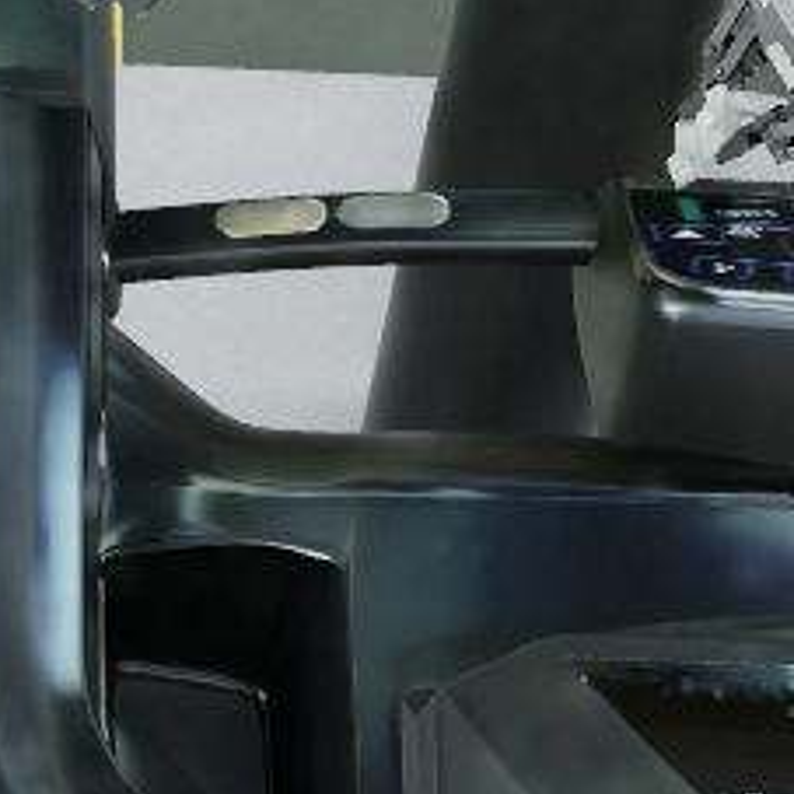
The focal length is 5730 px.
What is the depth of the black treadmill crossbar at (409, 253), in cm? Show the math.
Real span ≈ 21.9 cm
Opposite edges: (101, 253), (594, 253)
Span in pixels = 594 − 101 = 493 px
Depth = focal length × real span / span in pixels = 5730 × 21.9 / 493 = 254.5 cm
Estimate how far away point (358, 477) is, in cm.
245.3
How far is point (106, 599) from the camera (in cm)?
246.8
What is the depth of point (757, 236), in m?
2.491
